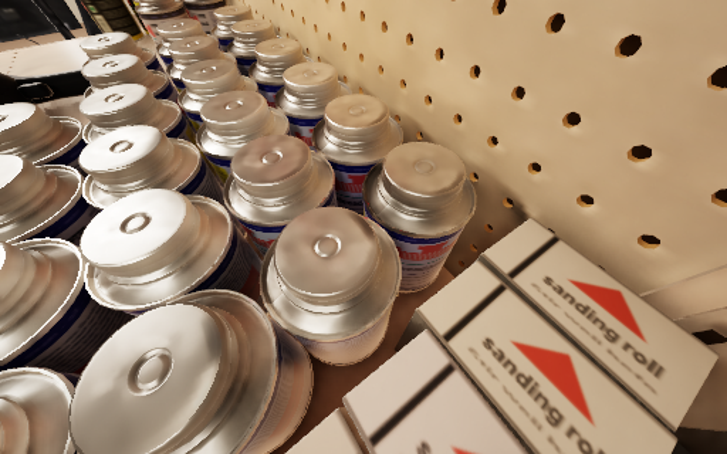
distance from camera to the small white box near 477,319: 9.4 centimeters
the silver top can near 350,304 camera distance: 10.0 centimeters
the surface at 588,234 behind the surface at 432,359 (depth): 2.8 centimeters
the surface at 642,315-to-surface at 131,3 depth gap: 38.8 centimeters
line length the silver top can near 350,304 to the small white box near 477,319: 5.0 centimeters
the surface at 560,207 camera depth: 12.0 centimeters
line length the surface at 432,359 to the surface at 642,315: 8.5 centimeters
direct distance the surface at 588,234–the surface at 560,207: 1.7 centimeters
